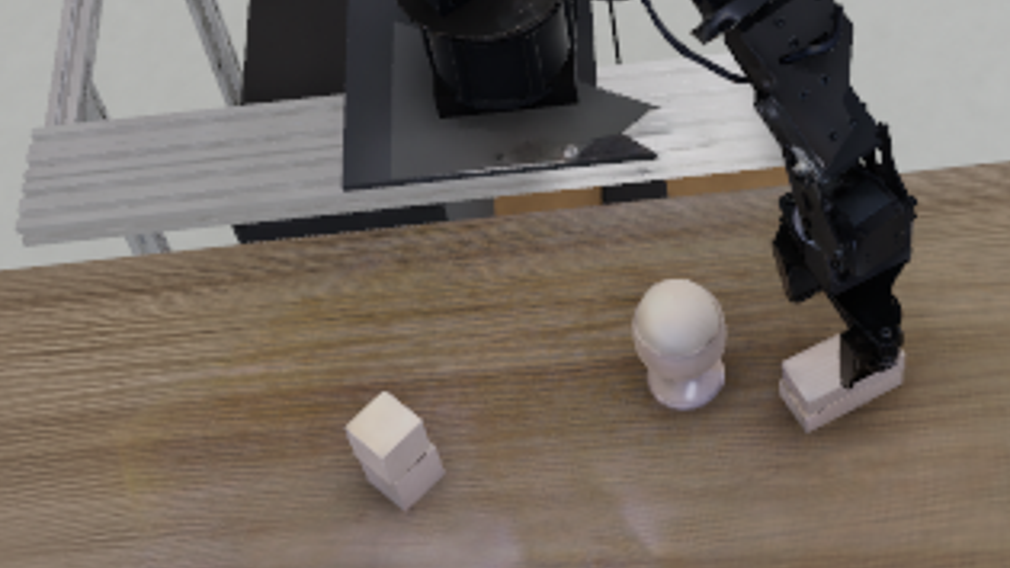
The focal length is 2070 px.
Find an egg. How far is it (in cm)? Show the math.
Position in the image: (681, 312)
Opposite edges: (638, 316), (717, 316)
Apparent span = 717 − 638 = 79 px
Real span ≈ 4.1 cm
Depth = focal length × real span / apparent span = 2070 × 4.1 / 79 = 107.4 cm
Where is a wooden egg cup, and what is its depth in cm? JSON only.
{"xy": [697, 367], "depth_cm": 108.8}
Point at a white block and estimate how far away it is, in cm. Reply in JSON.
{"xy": [383, 434], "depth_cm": 106.3}
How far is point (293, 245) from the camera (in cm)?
121.9
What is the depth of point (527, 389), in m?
1.143
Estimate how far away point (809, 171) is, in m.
0.939
